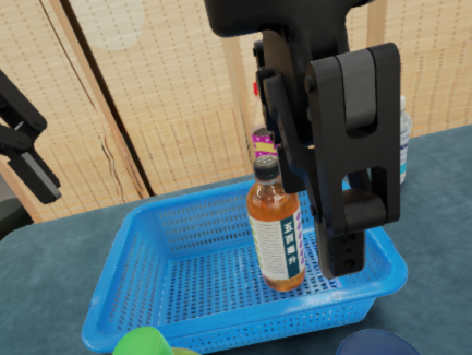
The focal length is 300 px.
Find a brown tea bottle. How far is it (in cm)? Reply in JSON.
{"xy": [268, 200], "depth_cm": 33.9}
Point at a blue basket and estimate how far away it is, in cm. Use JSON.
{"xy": [150, 227], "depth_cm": 50.7}
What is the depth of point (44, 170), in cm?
22.0
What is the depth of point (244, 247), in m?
0.527
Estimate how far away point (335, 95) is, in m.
0.087
